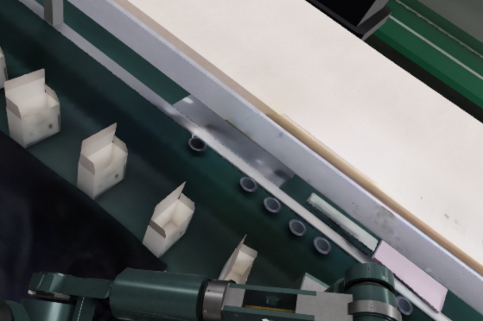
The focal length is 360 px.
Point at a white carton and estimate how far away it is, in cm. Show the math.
Position in the image: (160, 235)
Edge pixels: (144, 245), (189, 200)
Size in pixels = √((189 - 144)² + (245 - 200)²) = 64 px
True size ≈ 14.6 cm
Depth = focal length × true size / size in pixels = 360 × 14.6 / 64 = 82.1 cm
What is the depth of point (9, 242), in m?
0.621
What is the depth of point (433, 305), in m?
1.024
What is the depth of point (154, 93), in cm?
115.5
